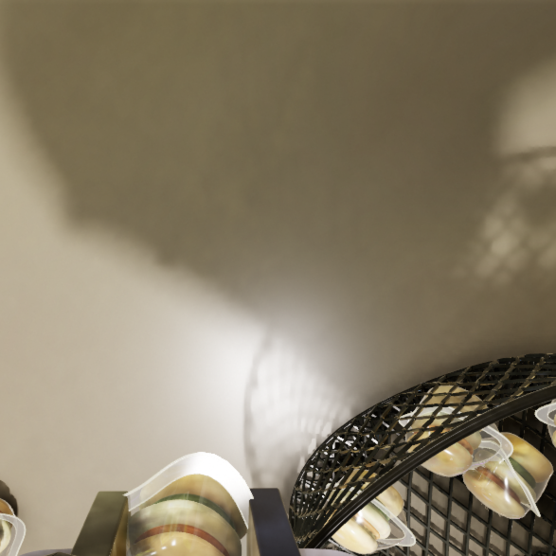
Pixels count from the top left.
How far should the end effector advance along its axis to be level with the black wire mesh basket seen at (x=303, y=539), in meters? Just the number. 0.043
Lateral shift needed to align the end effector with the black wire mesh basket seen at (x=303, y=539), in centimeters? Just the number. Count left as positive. -3.4
